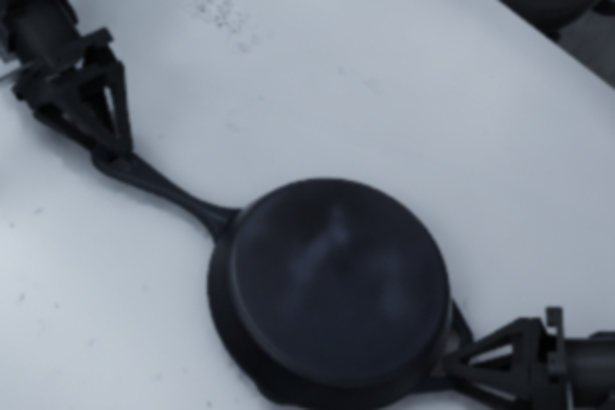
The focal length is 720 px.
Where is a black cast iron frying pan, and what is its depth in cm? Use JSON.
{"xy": [294, 310], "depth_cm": 58.4}
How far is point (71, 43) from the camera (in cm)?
59.8
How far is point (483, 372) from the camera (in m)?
0.59
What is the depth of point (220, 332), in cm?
58.9
